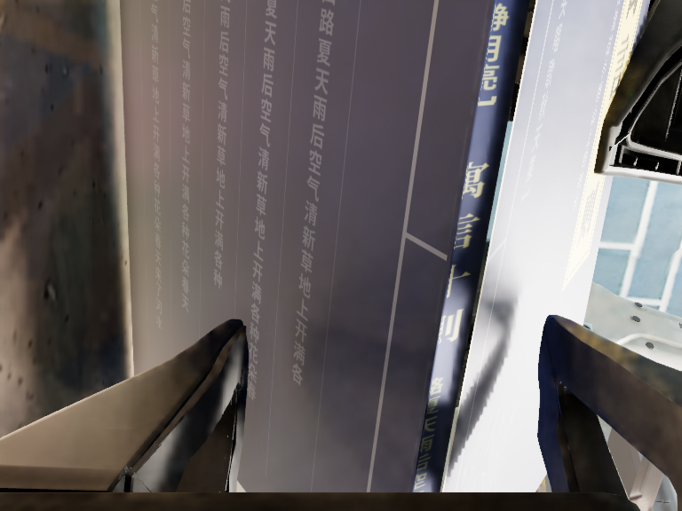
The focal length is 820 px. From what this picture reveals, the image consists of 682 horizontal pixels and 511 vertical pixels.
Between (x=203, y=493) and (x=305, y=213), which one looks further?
(x=305, y=213)

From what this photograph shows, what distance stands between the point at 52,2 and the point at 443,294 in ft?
0.37

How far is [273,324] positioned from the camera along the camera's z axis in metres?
0.16

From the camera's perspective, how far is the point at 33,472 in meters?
0.08

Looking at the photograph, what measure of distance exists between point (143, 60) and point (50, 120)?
0.03 metres

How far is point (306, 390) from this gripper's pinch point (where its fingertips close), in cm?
1.8

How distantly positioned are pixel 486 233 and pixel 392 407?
0.03 meters

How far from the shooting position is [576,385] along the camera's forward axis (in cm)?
13.4

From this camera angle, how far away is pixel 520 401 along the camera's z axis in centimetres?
19.4

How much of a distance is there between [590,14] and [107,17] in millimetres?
122

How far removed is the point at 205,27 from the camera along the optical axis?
0.17 meters

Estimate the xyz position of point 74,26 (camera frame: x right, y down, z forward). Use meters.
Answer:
(-0.061, -0.053, 0.189)

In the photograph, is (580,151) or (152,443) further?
(580,151)

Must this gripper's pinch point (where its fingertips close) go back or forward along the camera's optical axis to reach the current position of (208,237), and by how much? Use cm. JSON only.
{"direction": "forward", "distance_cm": 2.8}

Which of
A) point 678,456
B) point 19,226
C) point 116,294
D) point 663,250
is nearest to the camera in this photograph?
point 678,456

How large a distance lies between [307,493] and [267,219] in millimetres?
89

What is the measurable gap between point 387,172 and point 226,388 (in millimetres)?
42

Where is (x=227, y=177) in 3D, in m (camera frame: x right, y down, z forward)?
(-0.024, -0.016, 0.171)

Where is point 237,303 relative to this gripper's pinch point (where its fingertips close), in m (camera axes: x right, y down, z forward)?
(-0.032, -0.008, 0.021)

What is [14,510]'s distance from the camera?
0.07 meters

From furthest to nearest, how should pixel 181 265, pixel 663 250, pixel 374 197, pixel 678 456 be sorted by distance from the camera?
pixel 663 250 → pixel 181 265 → pixel 374 197 → pixel 678 456

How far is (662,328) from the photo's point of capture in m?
0.44

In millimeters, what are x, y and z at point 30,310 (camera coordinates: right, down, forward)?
(-69, 12, 181)

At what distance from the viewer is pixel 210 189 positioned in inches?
7.08

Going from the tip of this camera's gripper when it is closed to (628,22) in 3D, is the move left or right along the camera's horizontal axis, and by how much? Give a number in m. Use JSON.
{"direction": "right", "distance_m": 0.058}

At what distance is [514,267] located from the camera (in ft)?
0.46

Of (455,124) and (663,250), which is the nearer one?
(455,124)
